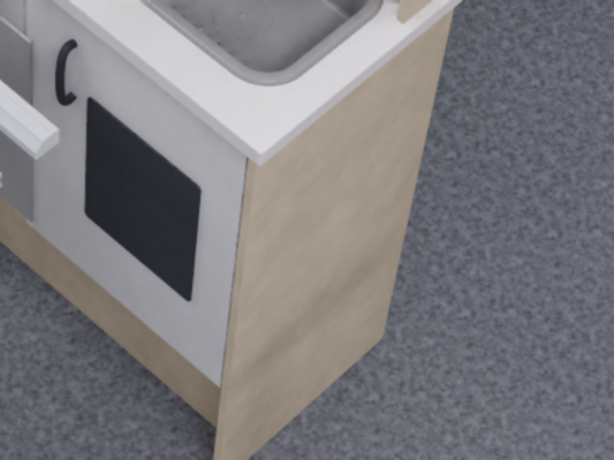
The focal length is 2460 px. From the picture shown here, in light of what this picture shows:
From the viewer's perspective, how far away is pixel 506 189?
2947mm

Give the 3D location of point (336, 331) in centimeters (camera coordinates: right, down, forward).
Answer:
(3.2, 11.1, 266.8)

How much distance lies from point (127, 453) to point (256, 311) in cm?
35.2

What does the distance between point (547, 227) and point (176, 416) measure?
1.692ft

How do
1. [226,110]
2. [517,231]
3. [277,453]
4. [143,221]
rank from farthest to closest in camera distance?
[517,231]
[277,453]
[143,221]
[226,110]

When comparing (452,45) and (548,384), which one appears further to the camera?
(452,45)

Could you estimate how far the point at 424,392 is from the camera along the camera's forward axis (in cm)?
277.8

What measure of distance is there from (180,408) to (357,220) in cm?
37.8

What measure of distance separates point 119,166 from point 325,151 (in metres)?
0.214

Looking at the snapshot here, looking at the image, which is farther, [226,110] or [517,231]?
[517,231]

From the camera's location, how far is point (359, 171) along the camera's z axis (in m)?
2.405

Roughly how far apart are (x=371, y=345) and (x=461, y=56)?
0.448 meters

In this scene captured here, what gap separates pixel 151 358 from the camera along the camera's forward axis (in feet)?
8.982

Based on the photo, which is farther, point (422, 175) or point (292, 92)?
point (422, 175)

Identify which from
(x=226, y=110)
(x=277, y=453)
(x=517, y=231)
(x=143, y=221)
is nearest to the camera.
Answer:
(x=226, y=110)

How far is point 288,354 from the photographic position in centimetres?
259.0

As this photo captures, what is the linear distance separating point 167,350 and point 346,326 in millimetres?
198

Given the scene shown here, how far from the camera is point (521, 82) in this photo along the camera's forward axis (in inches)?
119.71

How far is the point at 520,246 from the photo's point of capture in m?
2.902

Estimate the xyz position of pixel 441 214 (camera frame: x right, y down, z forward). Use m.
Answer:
(0.160, -0.018, 2.918)

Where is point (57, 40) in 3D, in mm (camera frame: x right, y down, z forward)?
(-235, -178, 2315)

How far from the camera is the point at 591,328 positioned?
2846 mm

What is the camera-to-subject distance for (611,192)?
9.704ft
